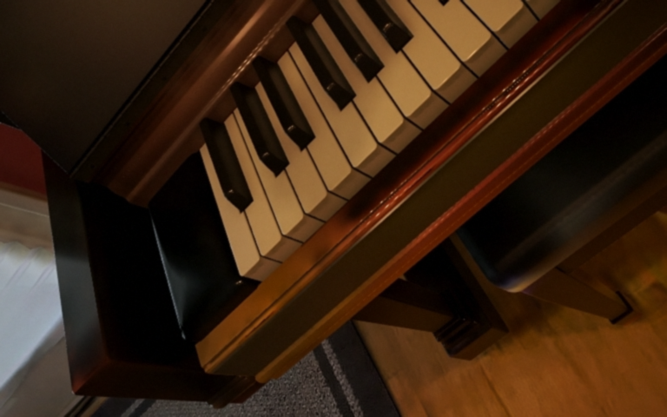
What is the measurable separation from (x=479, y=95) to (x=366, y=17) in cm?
11.1

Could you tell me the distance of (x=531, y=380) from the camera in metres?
1.013

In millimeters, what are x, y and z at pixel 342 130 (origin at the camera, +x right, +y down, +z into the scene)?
(6, -53, 405)

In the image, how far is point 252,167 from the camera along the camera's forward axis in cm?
46.0

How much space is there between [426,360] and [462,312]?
247 millimetres

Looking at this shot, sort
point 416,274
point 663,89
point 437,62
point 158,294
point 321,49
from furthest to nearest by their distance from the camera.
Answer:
point 416,274
point 663,89
point 158,294
point 321,49
point 437,62

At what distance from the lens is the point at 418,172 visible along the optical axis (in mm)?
381

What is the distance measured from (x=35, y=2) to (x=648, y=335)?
92.1 centimetres

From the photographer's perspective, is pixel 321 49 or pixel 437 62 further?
pixel 321 49

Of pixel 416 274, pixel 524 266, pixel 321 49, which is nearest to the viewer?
pixel 321 49

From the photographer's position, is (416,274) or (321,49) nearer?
(321,49)

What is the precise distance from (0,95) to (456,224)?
37.8 cm

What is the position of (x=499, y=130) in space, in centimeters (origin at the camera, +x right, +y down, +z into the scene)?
(10.3, -4.8, 37.1)

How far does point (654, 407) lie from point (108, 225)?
82.3 centimetres

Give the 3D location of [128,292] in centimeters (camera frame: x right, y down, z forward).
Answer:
(-15.7, 6.4, 45.9)

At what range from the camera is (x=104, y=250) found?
470 mm

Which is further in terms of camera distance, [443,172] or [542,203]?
[542,203]

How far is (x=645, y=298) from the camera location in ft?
3.076

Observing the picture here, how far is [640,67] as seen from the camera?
38.1 cm

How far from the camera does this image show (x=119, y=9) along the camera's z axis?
1.456ft

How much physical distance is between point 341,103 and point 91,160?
0.221m

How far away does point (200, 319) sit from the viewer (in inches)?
17.80

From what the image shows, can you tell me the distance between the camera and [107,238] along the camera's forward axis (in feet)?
1.579
